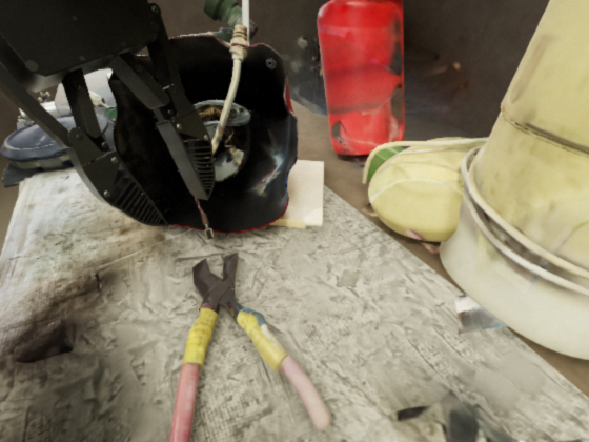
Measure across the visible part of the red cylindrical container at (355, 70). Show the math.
Real size ≈ 12.0 cm
Edge pixels: (322, 71), (403, 69)
Apparent size = √((403 - 322)² + (71 - 69)²) = 81 px
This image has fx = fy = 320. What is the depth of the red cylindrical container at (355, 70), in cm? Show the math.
Distance = focal length · real size / apparent size = 320 · 12.0 / 81 = 47.4 cm
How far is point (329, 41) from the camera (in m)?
0.457
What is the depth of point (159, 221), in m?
0.224
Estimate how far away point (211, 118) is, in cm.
37.5
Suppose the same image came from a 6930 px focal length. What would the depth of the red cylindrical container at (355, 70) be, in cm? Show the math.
Distance = focal length · real size / apparent size = 6930 · 12.0 / 81 = 1026.7 cm
